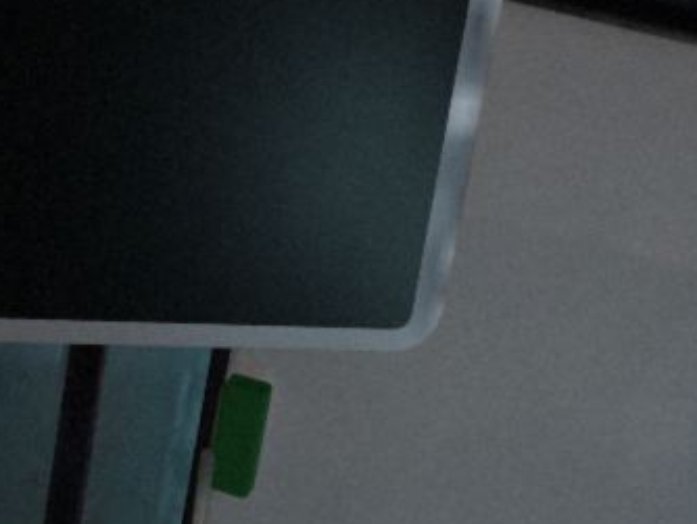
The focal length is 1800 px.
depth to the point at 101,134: 19.7 centimetres.
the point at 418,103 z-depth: 20.0 centimetres.
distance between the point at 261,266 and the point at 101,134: 2.5 centimetres.
